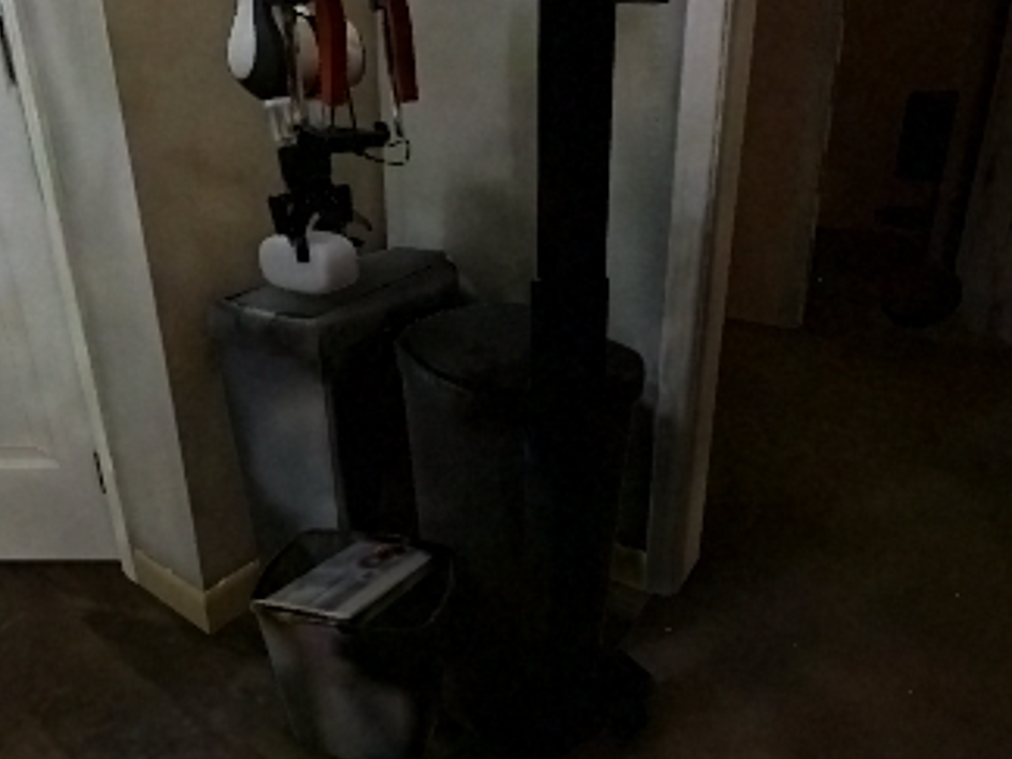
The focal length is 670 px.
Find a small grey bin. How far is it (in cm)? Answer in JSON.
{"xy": [313, 663], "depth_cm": 91.4}
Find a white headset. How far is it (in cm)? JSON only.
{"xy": [332, 263], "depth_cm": 99.5}
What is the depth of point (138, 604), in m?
1.30
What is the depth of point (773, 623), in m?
1.21
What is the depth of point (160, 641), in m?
1.21
